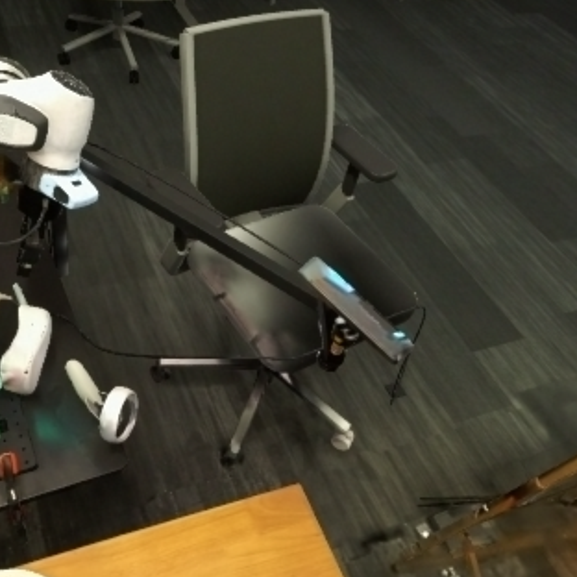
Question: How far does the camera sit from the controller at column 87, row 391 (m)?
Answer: Around 1.13 m.

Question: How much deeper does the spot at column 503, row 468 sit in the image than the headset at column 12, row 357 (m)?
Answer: Around 1.07 m.

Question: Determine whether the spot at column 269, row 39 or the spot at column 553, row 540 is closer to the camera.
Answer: The spot at column 269, row 39.

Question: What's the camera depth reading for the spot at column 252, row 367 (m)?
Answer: Around 2.03 m.

